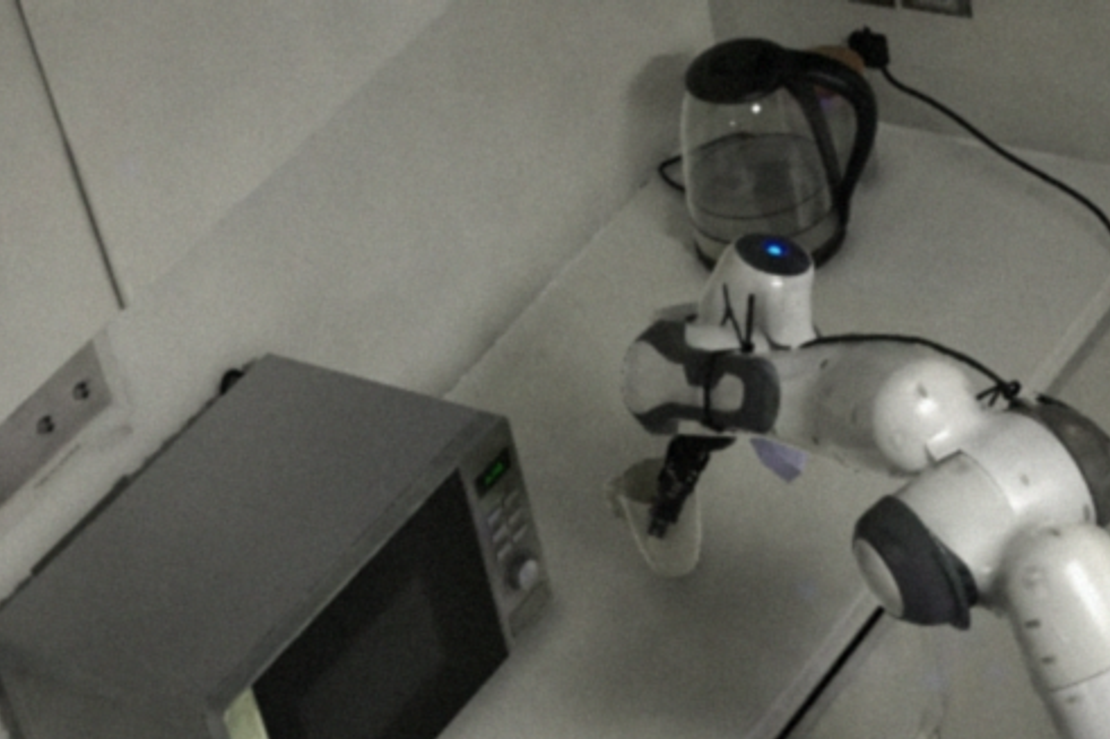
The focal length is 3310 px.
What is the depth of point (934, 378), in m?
2.544
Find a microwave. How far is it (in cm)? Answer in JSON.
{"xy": [145, 708], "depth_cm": 288.8}
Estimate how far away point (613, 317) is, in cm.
356.5
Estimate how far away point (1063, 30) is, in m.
3.486
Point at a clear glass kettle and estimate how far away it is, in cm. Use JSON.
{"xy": [740, 166], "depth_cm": 346.1}
